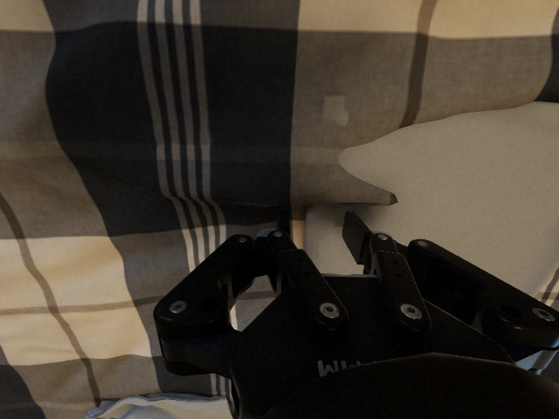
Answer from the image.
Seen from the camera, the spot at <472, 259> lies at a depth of 188 mm.
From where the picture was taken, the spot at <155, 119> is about 164 mm away.
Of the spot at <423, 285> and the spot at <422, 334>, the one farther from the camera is the spot at <423, 285>.
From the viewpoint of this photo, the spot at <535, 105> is 152 mm away.
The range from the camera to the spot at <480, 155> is 159 mm.
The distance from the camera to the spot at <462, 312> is 102 mm.
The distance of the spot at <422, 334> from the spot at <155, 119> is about 191 mm.
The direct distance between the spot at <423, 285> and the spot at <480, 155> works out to 106 mm.
